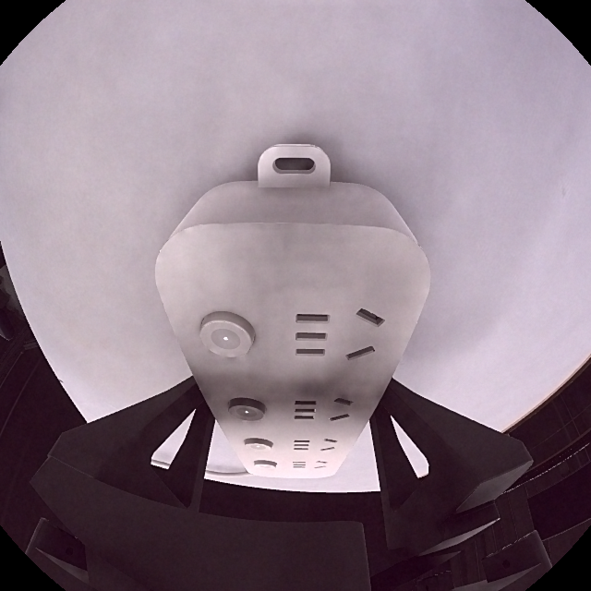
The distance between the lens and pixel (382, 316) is 61 mm.
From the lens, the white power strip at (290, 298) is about 58 mm away.
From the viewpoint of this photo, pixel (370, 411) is 93 mm away.
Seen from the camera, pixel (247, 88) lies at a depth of 55 mm.
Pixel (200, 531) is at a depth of 28 mm.
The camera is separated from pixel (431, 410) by 62 mm.
